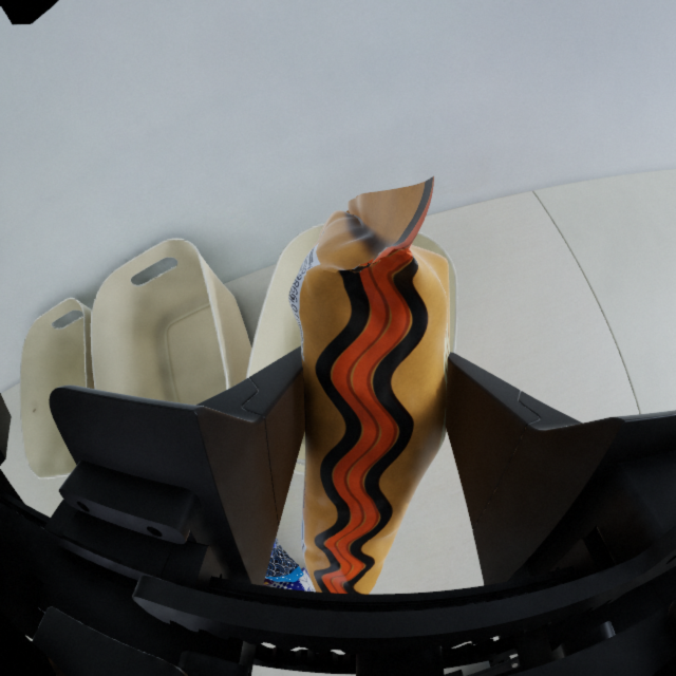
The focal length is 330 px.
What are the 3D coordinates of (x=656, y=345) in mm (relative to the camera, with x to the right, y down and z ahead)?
(534, 13, 375)

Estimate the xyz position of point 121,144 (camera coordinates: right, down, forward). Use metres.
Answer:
(-0.211, -0.190, 0.238)

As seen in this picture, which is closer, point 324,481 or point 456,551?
point 324,481

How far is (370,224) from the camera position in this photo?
8.0 centimetres

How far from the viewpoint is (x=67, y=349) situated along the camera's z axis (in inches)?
17.99

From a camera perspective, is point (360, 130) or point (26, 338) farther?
point (26, 338)

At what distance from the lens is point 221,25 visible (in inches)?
6.74

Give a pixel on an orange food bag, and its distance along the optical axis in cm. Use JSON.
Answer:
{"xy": [388, 417], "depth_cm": 7.3}

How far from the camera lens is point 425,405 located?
77 mm

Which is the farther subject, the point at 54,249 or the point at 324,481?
the point at 54,249

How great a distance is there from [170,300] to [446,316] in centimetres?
49.1

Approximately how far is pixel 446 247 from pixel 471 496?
0.451m

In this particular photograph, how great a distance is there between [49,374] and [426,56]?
2.286ft

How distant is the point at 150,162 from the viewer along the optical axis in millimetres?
273

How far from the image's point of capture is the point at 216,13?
0.158m

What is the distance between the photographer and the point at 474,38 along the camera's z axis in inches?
8.73

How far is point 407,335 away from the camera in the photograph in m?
0.068

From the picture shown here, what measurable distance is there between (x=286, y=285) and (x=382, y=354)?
301 mm
